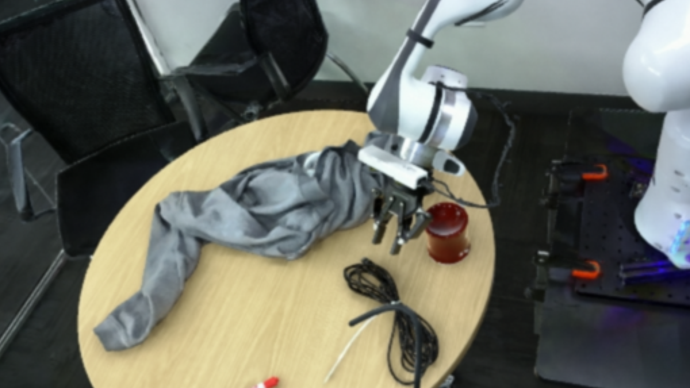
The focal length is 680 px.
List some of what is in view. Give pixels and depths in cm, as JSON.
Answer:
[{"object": "chair", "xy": [256, 42], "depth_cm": 213.9}, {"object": "grey sweatshirt", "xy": [294, 199], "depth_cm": 146.4}]

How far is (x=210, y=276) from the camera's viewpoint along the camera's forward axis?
58.73 inches

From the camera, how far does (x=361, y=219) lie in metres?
1.492

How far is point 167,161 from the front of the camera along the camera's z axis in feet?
7.108

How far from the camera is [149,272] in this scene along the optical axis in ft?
4.926

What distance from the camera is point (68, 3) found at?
6.774 feet

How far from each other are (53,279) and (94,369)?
1375 millimetres

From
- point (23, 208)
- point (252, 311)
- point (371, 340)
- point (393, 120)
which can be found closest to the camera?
point (393, 120)

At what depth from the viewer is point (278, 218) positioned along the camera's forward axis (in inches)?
59.51

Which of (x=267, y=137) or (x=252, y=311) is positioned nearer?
(x=252, y=311)

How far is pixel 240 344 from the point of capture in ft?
4.469

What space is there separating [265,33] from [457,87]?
1.142m

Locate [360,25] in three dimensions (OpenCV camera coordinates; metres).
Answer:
(0.061, -0.652, 2.636)

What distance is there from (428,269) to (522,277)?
917mm

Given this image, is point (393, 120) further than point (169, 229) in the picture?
No

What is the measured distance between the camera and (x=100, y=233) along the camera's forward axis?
2.027m

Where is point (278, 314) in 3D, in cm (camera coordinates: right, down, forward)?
(-13.6, 24.6, 139.0)

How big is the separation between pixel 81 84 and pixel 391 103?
56.22 inches
